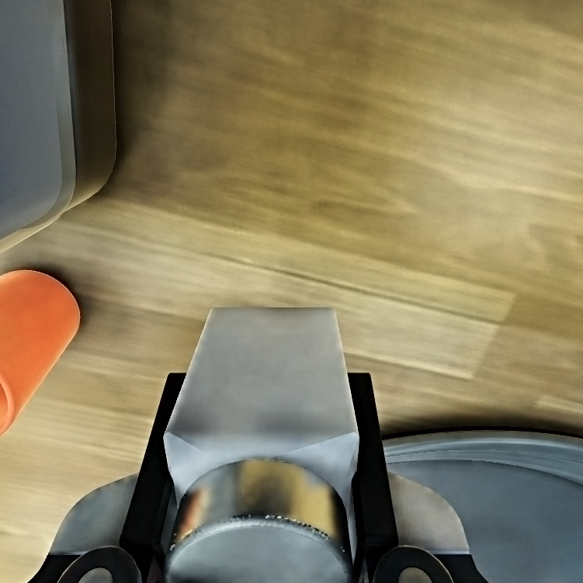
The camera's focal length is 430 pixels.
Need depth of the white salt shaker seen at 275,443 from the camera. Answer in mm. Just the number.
74

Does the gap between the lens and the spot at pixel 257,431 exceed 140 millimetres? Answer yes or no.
No

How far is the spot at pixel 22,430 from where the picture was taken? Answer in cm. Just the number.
19

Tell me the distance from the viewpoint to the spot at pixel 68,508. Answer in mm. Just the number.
211

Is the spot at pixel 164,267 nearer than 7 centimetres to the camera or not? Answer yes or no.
No

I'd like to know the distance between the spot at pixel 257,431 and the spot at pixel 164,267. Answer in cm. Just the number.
10

